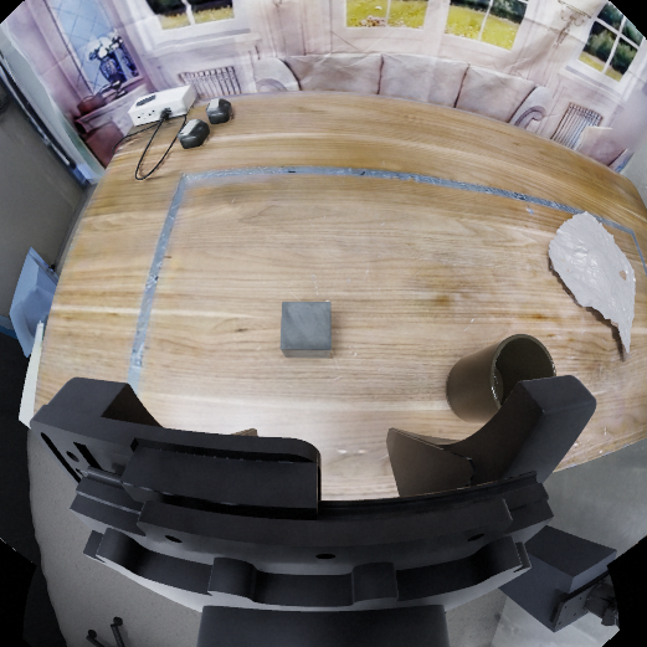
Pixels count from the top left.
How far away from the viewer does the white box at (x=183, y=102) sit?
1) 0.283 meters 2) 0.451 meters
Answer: 2) 0.451 meters
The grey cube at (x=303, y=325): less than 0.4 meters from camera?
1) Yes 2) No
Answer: 1) Yes
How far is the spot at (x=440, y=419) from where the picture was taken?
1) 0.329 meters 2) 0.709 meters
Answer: 1) 0.329 meters
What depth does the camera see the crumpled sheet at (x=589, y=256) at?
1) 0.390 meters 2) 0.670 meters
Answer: 1) 0.390 meters
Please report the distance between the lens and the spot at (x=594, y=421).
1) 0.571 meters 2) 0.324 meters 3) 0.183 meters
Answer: 2) 0.324 meters
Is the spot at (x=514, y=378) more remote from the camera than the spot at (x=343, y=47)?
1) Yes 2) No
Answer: 2) No
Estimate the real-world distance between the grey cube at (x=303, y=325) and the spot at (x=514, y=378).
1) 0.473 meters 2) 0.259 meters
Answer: 2) 0.259 meters
